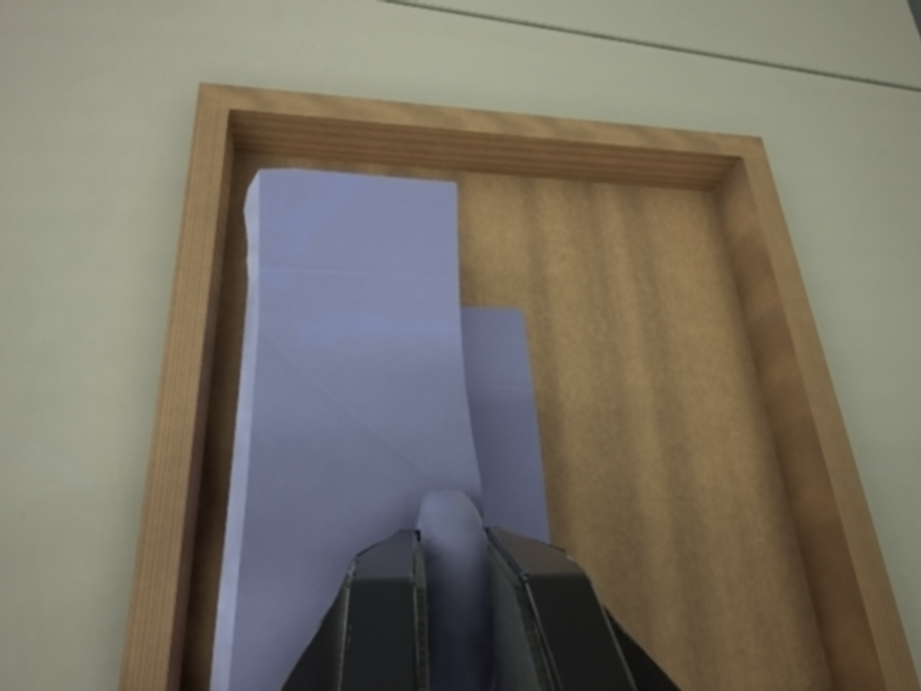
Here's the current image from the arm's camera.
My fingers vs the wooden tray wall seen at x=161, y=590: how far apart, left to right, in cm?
5.2cm left to line up with the wooden tray wall seen at x=161, y=590.
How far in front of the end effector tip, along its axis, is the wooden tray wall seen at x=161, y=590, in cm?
Looks like 2.2cm.
